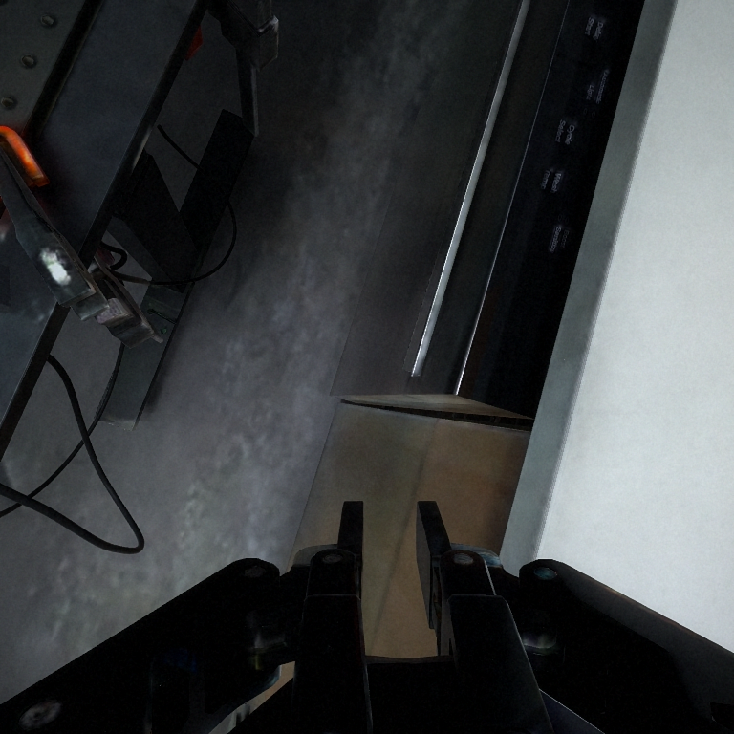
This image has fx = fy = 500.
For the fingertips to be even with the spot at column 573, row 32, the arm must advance 15 cm.
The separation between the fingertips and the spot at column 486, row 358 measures 13 cm.
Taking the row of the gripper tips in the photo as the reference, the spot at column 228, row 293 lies above it.
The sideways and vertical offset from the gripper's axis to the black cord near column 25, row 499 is 20 cm to the left and 3 cm down.
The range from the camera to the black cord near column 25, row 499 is 28 cm.
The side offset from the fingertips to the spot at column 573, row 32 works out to 11 cm to the right.
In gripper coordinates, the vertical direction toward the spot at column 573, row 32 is up.
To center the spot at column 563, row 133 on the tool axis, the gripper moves 11 cm to the right and 17 cm up.
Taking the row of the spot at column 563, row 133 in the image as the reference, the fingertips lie below it.
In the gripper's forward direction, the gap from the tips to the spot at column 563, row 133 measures 14 cm.
